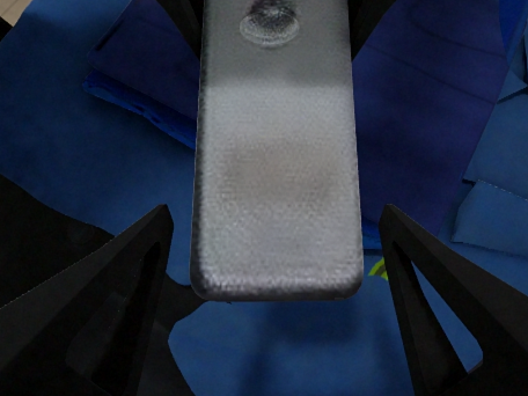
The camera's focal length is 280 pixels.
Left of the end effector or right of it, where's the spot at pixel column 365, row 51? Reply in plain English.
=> Pretty sure it's right.
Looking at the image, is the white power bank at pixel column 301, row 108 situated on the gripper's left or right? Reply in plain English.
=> The white power bank? right.
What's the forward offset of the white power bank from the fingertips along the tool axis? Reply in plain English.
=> Looks like 3.3 cm.
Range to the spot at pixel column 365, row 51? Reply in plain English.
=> 28.0 cm from the camera.
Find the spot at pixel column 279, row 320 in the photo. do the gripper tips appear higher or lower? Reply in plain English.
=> In the photo, the gripper tips appear higher than the spot at pixel column 279, row 320.
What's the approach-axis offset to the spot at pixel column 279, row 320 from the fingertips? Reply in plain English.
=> About 3.2 cm, forward only.
